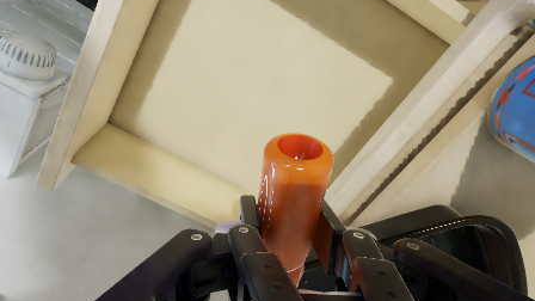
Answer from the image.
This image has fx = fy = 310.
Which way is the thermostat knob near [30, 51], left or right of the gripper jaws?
left

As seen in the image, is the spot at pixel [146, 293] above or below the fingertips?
below

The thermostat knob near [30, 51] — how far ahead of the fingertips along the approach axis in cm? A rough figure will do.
21 centimeters

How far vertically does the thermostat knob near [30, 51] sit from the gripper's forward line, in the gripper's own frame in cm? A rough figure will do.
10 centimeters up

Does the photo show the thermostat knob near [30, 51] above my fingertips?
yes

